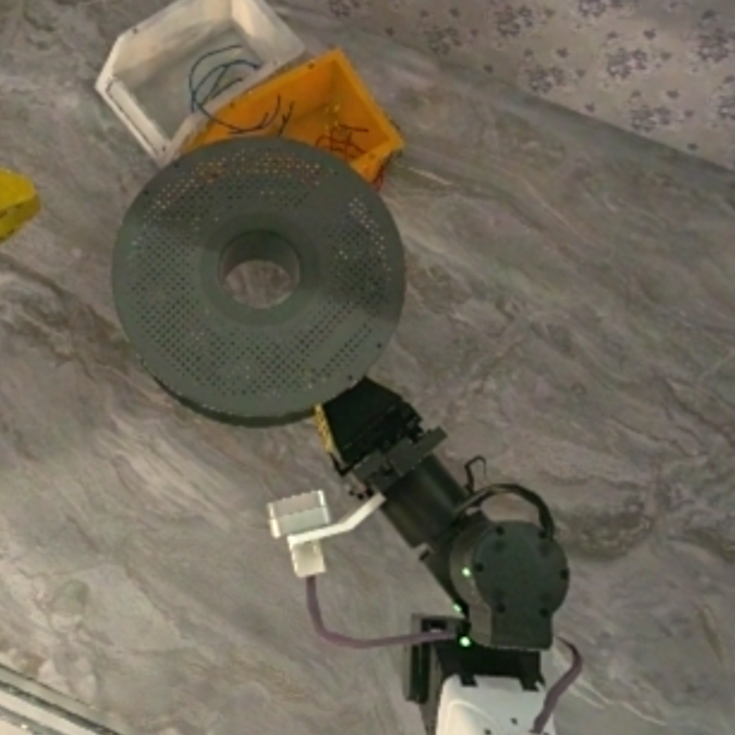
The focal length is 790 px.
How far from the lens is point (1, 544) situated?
69.2 centimetres

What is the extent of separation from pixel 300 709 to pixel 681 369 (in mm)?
487

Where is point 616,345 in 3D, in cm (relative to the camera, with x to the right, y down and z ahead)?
(24.6, -2.4, 82.3)

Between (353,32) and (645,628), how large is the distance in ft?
2.183

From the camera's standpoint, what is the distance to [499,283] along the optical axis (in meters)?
0.816

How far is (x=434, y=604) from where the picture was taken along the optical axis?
74.5 cm

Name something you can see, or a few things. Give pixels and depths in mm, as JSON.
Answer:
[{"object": "dark grey round spool", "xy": [281, 345], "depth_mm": 515}]

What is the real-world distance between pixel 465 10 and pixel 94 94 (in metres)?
0.394

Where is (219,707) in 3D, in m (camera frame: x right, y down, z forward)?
(-0.131, 0.292, 0.699)

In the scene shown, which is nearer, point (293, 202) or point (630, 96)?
point (293, 202)

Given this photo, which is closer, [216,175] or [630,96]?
[216,175]

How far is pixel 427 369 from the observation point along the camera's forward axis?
78.7 centimetres

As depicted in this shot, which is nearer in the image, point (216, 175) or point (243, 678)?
point (216, 175)

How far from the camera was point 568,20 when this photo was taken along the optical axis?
2.443ft

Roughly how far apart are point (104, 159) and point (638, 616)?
677 mm

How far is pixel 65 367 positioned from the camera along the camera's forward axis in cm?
73.0

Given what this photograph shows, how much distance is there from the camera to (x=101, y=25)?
804mm

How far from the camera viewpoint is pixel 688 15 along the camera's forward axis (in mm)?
697
